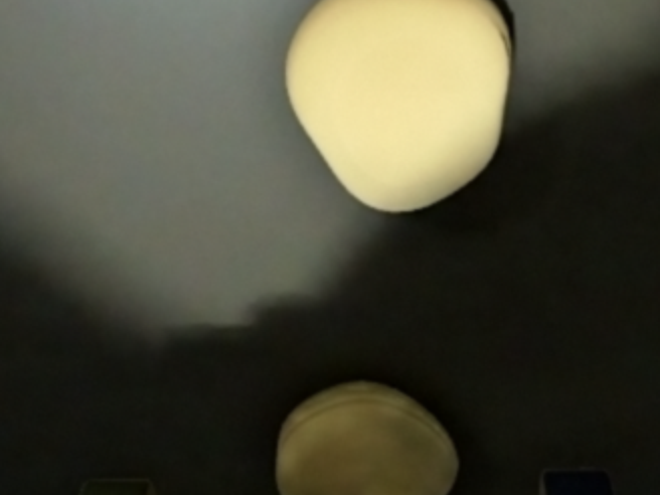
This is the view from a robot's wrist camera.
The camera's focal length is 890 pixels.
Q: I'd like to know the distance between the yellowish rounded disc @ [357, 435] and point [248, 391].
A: 1.6 cm.
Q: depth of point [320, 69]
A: 8.5 cm.
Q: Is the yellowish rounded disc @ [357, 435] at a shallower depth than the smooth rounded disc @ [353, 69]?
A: No.
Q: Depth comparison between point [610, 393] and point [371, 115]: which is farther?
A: Point [610, 393].
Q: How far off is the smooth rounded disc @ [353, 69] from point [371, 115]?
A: 0.5 cm.
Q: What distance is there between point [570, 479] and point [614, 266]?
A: 2.6 cm.
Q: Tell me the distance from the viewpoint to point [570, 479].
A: 9.6 cm.
